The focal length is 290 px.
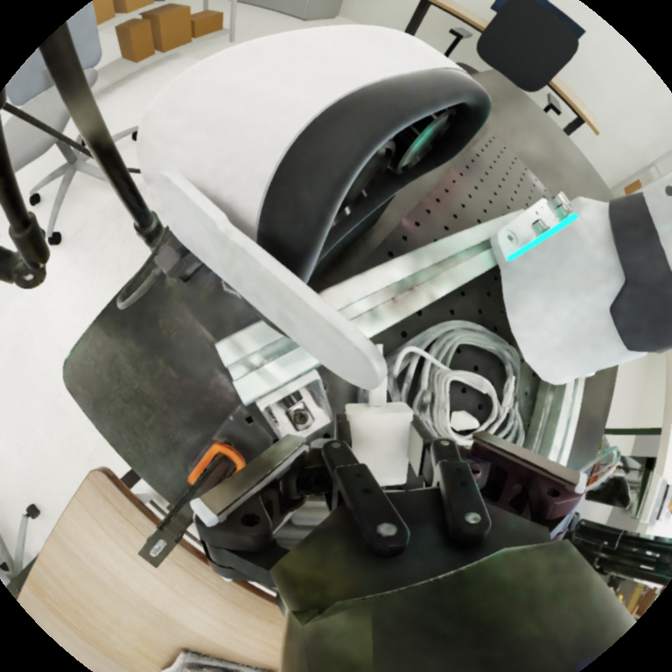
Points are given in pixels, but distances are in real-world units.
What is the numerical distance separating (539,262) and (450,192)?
0.15m

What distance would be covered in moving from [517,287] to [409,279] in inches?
3.57

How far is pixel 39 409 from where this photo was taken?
664 millimetres

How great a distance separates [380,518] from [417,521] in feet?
0.05

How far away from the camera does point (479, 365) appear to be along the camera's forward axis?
0.787 ft

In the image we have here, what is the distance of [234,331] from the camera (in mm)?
207

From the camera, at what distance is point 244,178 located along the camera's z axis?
6.3 cm

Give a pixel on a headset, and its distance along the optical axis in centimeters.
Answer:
(275, 185), 6.3 centimeters

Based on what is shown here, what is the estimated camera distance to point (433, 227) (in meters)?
0.26

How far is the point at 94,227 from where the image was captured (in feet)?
2.76

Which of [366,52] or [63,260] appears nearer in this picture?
[366,52]

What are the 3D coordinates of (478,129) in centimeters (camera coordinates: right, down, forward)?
(8.7, -12.6, 12.7)

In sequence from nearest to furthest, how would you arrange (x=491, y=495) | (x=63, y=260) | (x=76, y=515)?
(x=491, y=495)
(x=76, y=515)
(x=63, y=260)

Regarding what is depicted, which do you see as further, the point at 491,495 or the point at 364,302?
the point at 364,302

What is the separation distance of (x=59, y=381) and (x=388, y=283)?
4.018 feet

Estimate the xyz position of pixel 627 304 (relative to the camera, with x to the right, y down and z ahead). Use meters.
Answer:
(0.179, -0.020, 0.109)

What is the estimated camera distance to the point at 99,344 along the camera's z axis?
0.18 metres

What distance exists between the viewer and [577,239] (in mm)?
140
